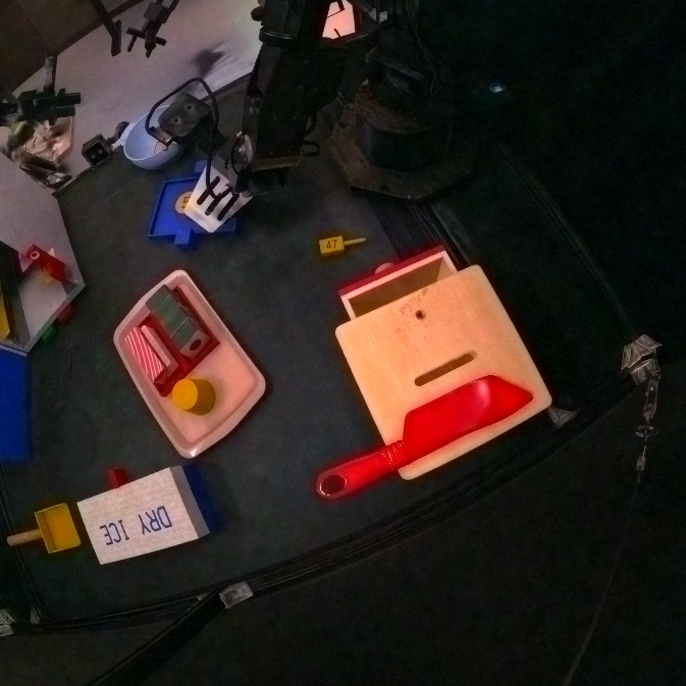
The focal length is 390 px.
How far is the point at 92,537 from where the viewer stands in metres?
0.382

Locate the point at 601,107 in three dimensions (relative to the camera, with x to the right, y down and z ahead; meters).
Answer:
(0.263, -0.238, 0.279)

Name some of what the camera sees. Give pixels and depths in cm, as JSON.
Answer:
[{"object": "wooden drawer box", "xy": [401, 324], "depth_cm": 33.9}, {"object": "large box", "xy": [25, 236], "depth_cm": 39.7}, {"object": "cooler", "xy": [158, 512], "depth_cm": 37.9}, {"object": "shovel", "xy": [56, 533], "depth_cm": 44.9}]

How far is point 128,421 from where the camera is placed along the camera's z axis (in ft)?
1.550

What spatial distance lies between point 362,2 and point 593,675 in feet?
3.196

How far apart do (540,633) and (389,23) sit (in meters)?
0.485

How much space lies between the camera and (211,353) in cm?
47.3

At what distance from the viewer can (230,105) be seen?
570mm

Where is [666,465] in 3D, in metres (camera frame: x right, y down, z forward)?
(0.196, 0.084, 0.173)

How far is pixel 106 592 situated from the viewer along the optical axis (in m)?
0.425

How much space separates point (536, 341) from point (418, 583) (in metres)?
0.311

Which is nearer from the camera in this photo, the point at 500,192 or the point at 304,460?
the point at 304,460

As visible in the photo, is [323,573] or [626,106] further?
[323,573]

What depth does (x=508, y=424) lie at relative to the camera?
308 millimetres

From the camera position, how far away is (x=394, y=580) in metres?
0.271

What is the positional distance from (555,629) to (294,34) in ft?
1.200

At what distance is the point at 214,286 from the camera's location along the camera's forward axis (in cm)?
49.4

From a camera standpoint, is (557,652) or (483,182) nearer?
(557,652)
